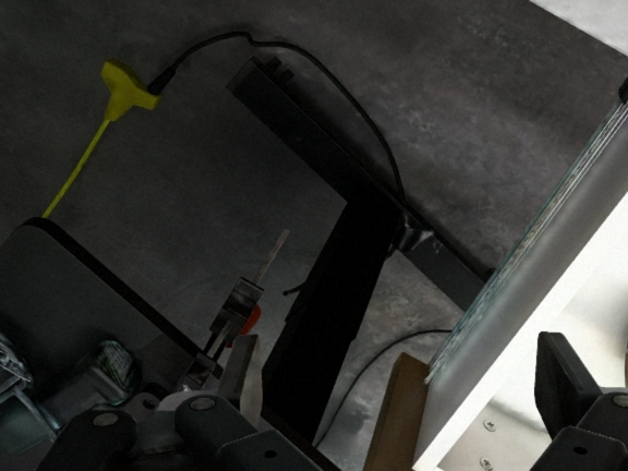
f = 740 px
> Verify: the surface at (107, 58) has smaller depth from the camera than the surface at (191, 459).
No.
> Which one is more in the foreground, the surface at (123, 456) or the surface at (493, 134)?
The surface at (123, 456).
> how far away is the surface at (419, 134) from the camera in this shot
Approximately 1.25 m.
